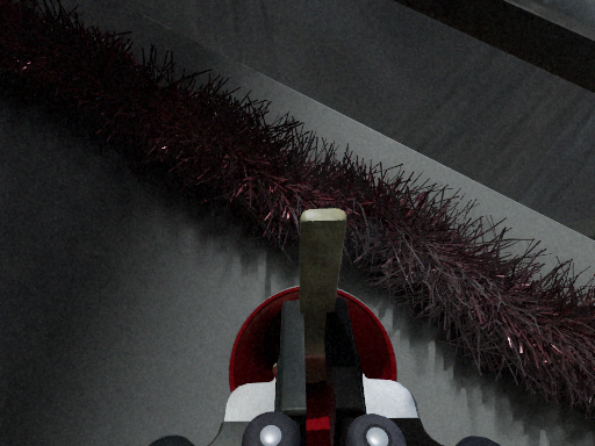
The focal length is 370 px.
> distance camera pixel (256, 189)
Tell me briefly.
From the lens, pixel (256, 189) is about 28.5 centimeters away.
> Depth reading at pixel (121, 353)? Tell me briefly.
From the lens, pixel (121, 353) is about 29.3 centimeters away.
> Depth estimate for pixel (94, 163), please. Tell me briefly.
Measured from the camera, pixel (94, 163) is 32.3 centimeters away.
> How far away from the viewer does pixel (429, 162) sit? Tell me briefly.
In camera coordinates, pixel (429, 162) has a depth of 32.4 centimeters.
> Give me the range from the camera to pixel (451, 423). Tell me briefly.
Pixel (451, 423) has a depth from the camera of 28.4 centimeters.
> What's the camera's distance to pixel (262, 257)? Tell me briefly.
Pixel (262, 257) sits 30.8 centimeters from the camera.
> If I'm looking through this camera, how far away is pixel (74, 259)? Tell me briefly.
The camera sees pixel (74, 259) at a depth of 30.7 centimeters.
